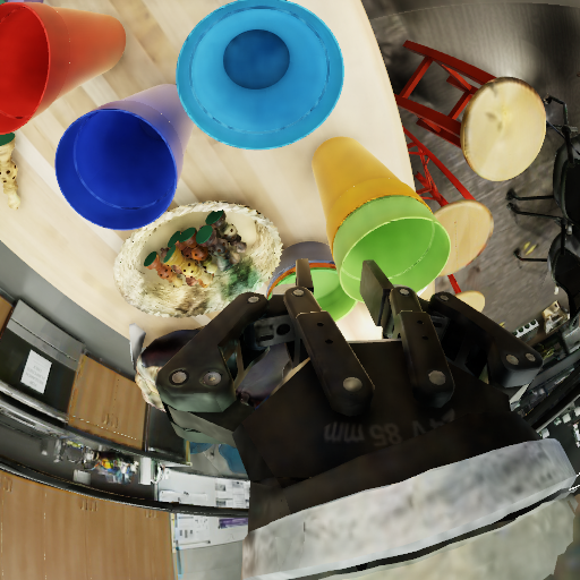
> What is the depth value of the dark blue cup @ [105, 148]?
191 millimetres.
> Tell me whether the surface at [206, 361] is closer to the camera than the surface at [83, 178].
Yes.
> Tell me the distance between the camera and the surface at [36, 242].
328 millimetres.
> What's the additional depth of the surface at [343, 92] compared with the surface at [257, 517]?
205 millimetres.
